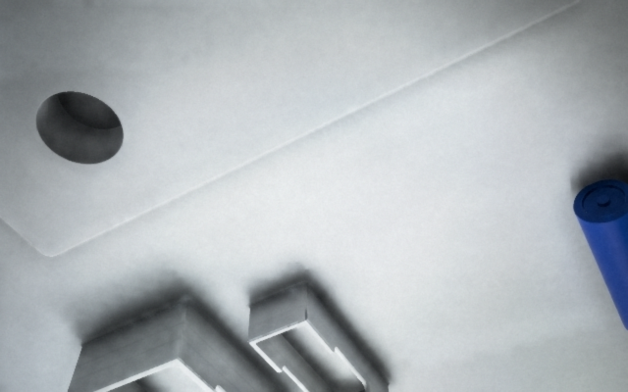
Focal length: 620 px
The spot at pixel (519,227) vs the spot at pixel (624,374), which is nearer the lens?
Answer:
Between the spot at pixel (519,227) and the spot at pixel (624,374), the one closer to the camera is the spot at pixel (519,227).
Could you estimate how far the spot at pixel (318,74) is from the camera? Report lengths in cm.
Answer:
In camera coordinates, the spot at pixel (318,74) has a depth of 11.9 cm.
Straight-line distance, the spot at pixel (318,74) to the spot at pixel (50,184)? Report lengths in cm.
Answer:
The straight-line distance between the spot at pixel (318,74) and the spot at pixel (50,184) is 6.3 cm.
Is the spot at pixel (13,255) farther from the camera than the spot at pixel (50,184), or is it the other way around?
Answer:
Of the two, the spot at pixel (13,255) and the spot at pixel (50,184), the farther is the spot at pixel (13,255).
distance from camera to the spot at pixel (130,371)? Report lengths in cm.
Answer:
The distance between the lens and the spot at pixel (130,371) is 16.6 cm.
